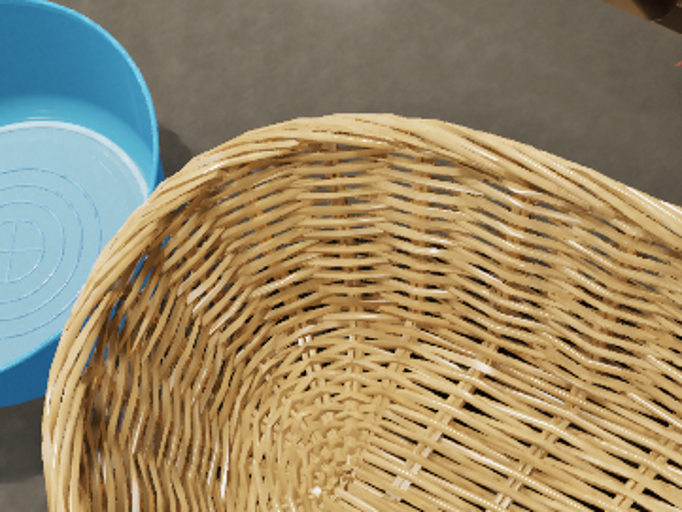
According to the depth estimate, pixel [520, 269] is 386 mm from the camera.
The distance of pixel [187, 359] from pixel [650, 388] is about 116 mm.
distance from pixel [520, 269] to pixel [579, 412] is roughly 42 mm
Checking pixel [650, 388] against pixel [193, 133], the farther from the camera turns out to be pixel [193, 133].
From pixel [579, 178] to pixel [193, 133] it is 142 mm.
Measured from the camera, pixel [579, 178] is 361 mm away.
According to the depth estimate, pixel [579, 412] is 400 mm from the camera.
